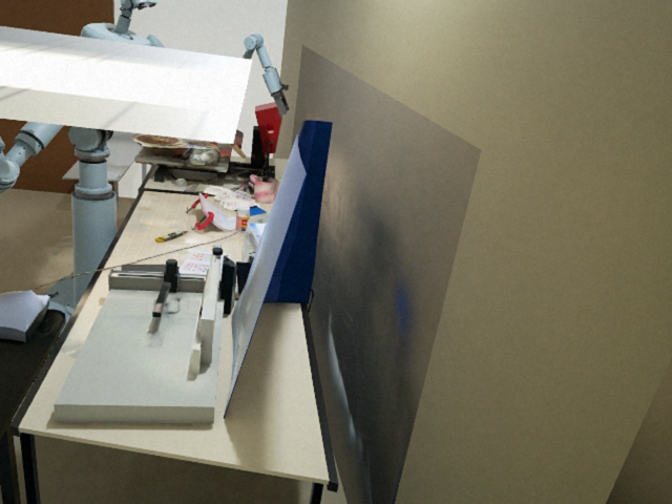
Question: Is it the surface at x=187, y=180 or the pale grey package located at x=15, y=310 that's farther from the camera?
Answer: The surface at x=187, y=180.

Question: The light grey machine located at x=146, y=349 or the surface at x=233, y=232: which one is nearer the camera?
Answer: The light grey machine located at x=146, y=349.

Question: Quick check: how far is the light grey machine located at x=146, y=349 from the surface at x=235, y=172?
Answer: Approx. 163 cm.

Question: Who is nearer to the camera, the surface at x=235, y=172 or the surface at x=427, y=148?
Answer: The surface at x=427, y=148.

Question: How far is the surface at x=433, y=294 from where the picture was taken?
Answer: Approx. 140 cm.

